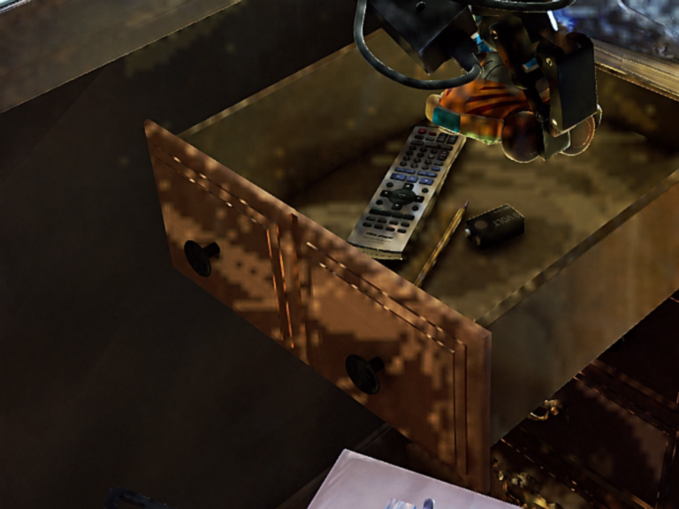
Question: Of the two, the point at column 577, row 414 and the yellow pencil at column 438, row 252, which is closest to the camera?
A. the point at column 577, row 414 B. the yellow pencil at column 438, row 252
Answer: B

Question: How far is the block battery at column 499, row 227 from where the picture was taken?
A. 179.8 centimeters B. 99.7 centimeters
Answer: B

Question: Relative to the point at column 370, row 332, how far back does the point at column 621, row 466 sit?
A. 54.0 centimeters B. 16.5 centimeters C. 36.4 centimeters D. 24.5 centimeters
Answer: C

